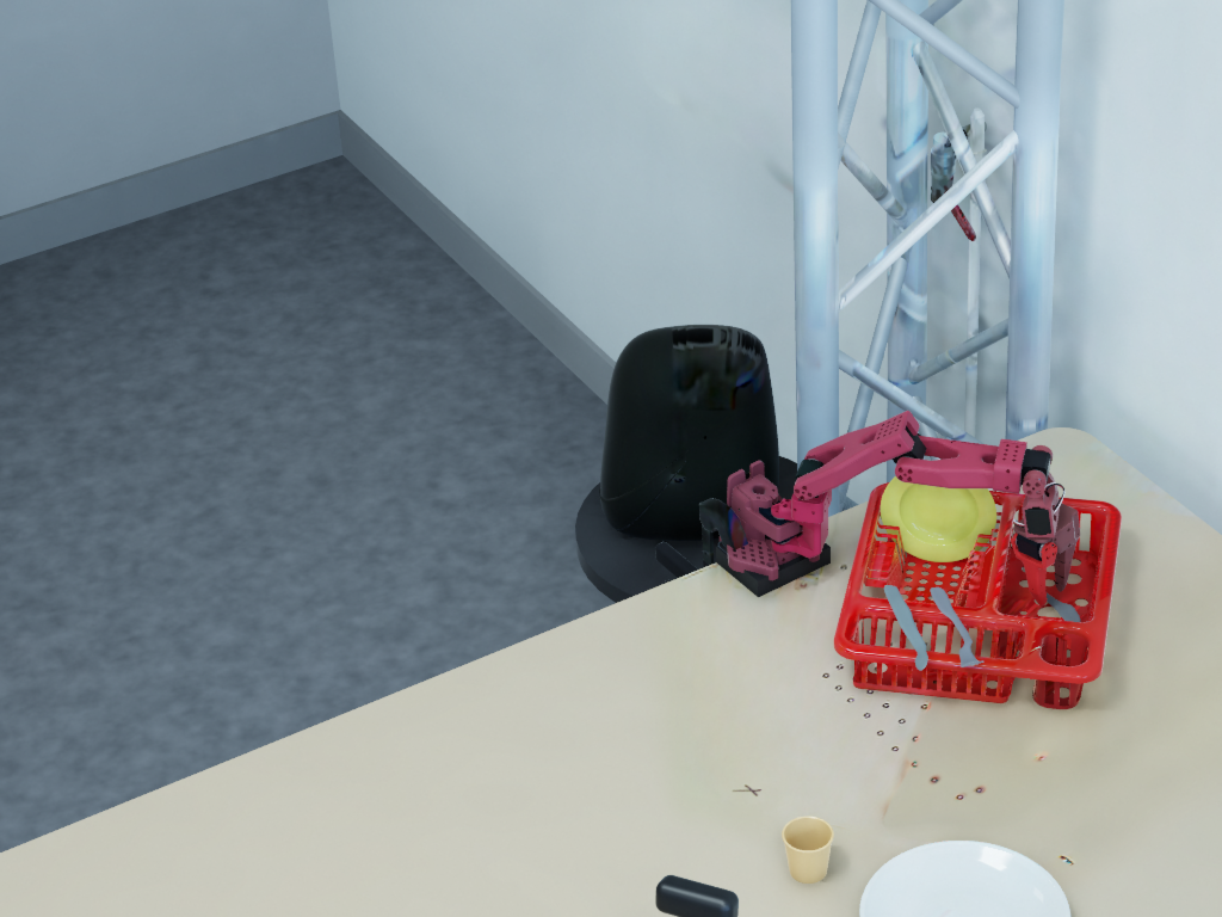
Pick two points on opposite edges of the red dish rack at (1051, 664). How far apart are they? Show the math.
Physical size ≈ 27.6 cm
Edges: (848, 581), (1110, 608)
Apparent size = √((1110 - 848)² + (608 - 581)²) = 263 px
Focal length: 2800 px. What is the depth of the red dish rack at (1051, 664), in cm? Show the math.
Depth = focal length · physical size / apparent size = 2800 · 27.6 / 263 = 293.8 cm
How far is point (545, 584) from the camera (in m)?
4.293
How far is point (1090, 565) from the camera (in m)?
3.079
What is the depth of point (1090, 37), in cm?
314.8
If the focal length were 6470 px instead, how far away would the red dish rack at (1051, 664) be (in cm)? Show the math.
Depth = focal length · physical size / apparent size = 6470 · 27.6 / 263 = 679.0 cm
